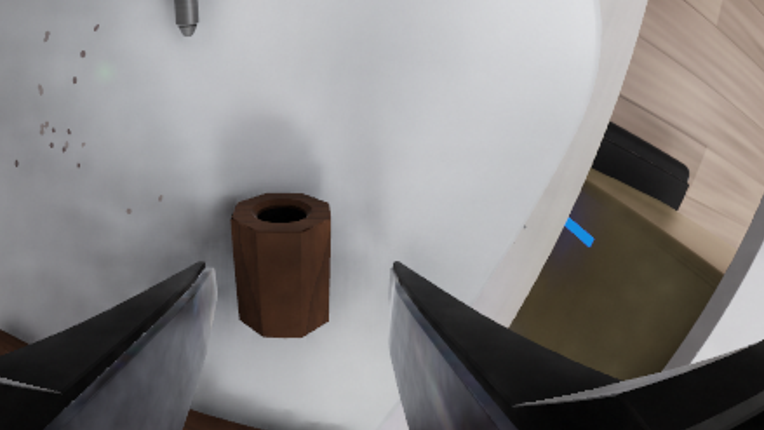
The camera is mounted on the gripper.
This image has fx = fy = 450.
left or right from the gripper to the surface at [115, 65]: Left.
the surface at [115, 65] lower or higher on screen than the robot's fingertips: Higher.
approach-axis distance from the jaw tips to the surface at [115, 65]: 8mm.
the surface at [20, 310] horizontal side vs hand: Left.
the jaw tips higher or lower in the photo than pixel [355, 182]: Lower.
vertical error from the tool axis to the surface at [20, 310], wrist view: Down 22mm.
